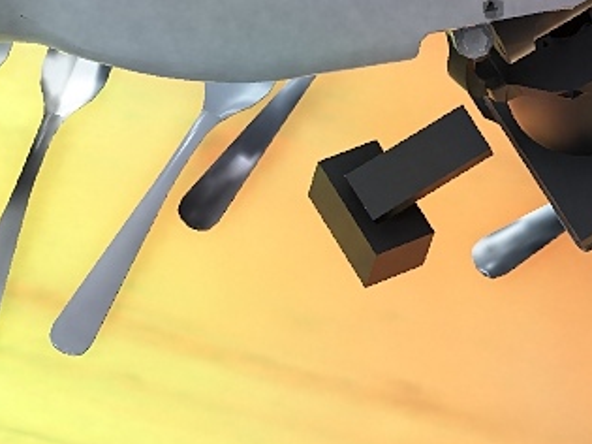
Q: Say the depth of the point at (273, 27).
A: 1.29 m
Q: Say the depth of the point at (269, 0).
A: 1.29 m
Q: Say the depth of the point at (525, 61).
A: 1.39 m
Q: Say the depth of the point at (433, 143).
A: 1.44 m
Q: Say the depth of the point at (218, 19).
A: 1.29 m
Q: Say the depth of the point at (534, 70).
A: 1.39 m
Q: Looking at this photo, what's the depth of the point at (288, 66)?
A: 1.30 m
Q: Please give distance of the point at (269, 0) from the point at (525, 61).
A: 0.13 m
